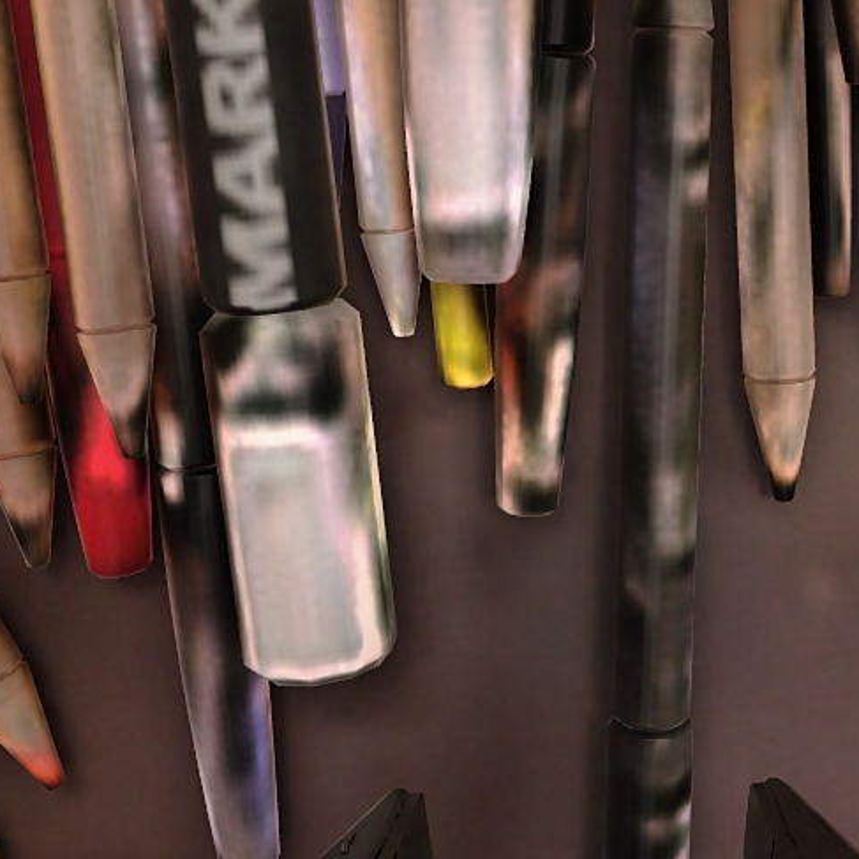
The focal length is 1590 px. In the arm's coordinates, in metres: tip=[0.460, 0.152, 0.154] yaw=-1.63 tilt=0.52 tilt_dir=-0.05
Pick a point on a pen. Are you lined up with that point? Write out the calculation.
Pen: pixel (658, 201)
Going straight down, the gripper lands at: (591, 578)
Error right in the image ≈ 0.008 m
Error up in the image ≈ 0.047 m
Image right, in the arm's axes = (cos(yaw), sin(yaw)) = (cos(-1.63), sin(-1.63)) = (-0.059, -0.998)
Image up, in the arm's axes = (-sin(yaw), cos(yaw)) = (0.998, -0.059)
Move = error right · image right + error up · image up = 0.008 · (-0.059, -0.998) + 0.047 · (0.998, -0.059) = (0.046, -0.011) m
Target = tip + move = (0.460, 0.152) + (0.046, -0.011) = (0.506, 0.141) m
Distance to move = √(0.046² + (-0.011)²) = 0.047 m
Lined up (within 0.02 m)? 0.047 ≥ 0.02, so no
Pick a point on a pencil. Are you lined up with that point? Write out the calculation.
Pencil: pixel (778, 133)
Going straight down, the gripper lands at: (591, 578)
Error right in the image ≈ 0.022 m
Error up in the image ≈ 0.054 m
Image right, in the arm's axes = (cos(yaw), sin(yaw)) = (cos(-1.63), sin(-1.63)) = (-0.059, -0.998)
Image up, in the arm's axes = (-sin(yaw), cos(yaw)) = (0.998, -0.059)
Move = error right · image right + error up · image up = 0.022 · (-0.059, -0.998) + 0.054 · (0.998, -0.059) = (0.053, -0.025) m
Target = tip + move = (0.460, 0.152) + (0.053, -0.025) = (0.513, 0.127) m
Distance to move = √(0.053² + (-0.025)²) = 0.059 m
Lined up (within 0.02 m)? 0.059 ≥ 0.02, so no
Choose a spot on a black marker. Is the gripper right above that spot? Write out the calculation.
Black marker: pixel (267, 96)
Going straight down, the gripper lands at: (591, 578)
Error right in the image ≈ -0.032 m
Error up in the image ≈ 0.058 m
Image right, in the arm's axes = (cos(yaw), sin(yaw)) = (cos(-1.63), sin(-1.63)) = (-0.059, -0.998)
Image up, in the arm's axes = (-sin(yaw), cos(yaw)) = (0.998, -0.059)
Move = error right · image right + error up · image up = -0.032 · (-0.059, -0.998) + 0.058 · (0.998, -0.059) = (0.060, 0.029) m
Target = tip + move = (0.460, 0.152) + (0.060, 0.029) = (0.520, 0.181) m
Distance to move = √(0.060² + 0.029²) = 0.067 m
Lined up (within 0.02 m)? 0.067 ≥ 0.02, so no
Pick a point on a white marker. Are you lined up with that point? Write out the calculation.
White marker: pixel (498, 6)
Going straight down, the gripper lands at: (591, 578)
Error right in the image ≈ -0.009 m
Error up in the image ≈ 0.068 m
Image right, in the arm's axes = (cos(yaw), sin(yaw)) = (cos(-1.63), sin(-1.63)) = (-0.059, -0.998)
Image up, in the arm's axes = (-sin(yaw), cos(yaw)) = (0.998, -0.059)
Move = error right · image right + error up · image up = -0.009 · (-0.059, -0.998) + 0.068 · (0.998, -0.059) = (0.068, 0.005) m
Target = tip + move = (0.460, 0.152) + (0.068, 0.005) = (0.528, 0.157) m
Distance to move = √(0.068² + 0.005²) = 0.068 m
Lined up (within 0.02 m)? 0.068 ≥ 0.02, so no
